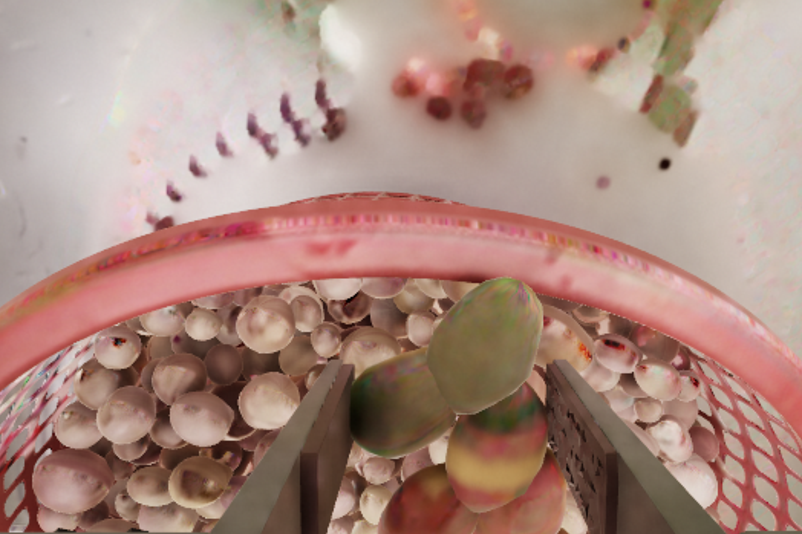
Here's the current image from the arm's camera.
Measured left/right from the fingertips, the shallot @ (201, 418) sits 9 cm left.
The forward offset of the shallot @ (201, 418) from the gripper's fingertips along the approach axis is 7 cm.
